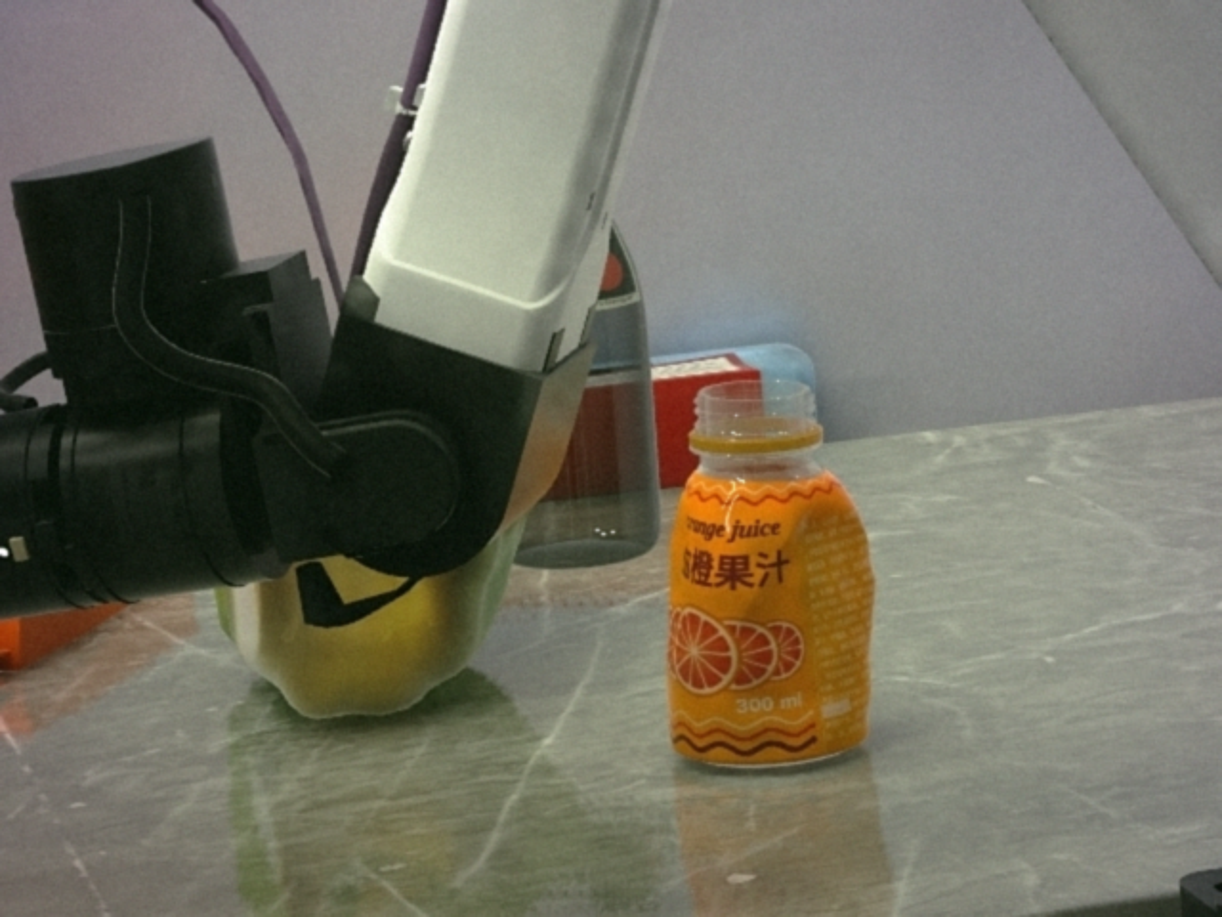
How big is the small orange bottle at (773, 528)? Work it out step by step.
Physical size: about 12.1 cm
Edge pixels: (766, 765), (779, 380)
Size in pixels = sqrt((779 - 766)^2 + (765 - 380)^2) = 385 px
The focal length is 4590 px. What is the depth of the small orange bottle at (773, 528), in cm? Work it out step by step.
Depth = focal length * physical size / size in pixels = 4590 * 12.1 / 385 = 144.3 cm
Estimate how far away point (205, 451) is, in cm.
123.2
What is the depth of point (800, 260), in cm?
196.2
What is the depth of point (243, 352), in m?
1.25
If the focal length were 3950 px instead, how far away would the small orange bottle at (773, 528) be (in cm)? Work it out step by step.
Depth = focal length * physical size / size in pixels = 3950 * 12.1 / 385 = 124.1 cm
